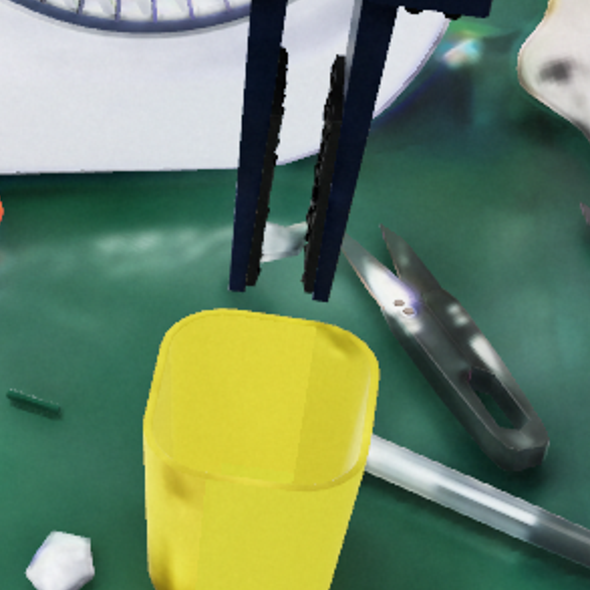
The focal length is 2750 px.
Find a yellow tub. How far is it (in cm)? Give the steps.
Position in the image: (295, 419)
Edges: (145, 451), (360, 483)
Apparent size = sqrt((360 - 145)^2 + (483 - 451)^2) = 217 px
Real size ≈ 5.1 cm
Distance from the camera = focal length * real size / apparent size = 2750 * 5.1 / 217 = 64.6 cm
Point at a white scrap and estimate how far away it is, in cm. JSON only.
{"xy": [61, 578], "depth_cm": 67.7}
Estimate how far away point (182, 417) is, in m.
0.694
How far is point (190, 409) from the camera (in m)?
0.696
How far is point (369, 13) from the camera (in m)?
0.576
